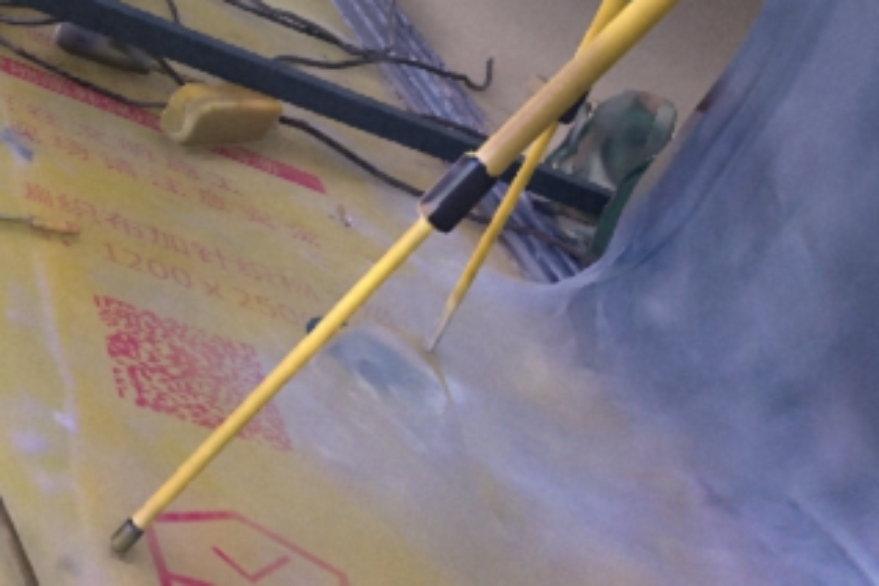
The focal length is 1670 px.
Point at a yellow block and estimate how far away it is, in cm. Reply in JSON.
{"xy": [216, 106], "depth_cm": 163.2}
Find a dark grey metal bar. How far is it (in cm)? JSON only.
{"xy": [228, 67], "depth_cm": 168.2}
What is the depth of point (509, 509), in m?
1.27
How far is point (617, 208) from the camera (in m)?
1.90
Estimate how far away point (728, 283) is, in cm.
152.9
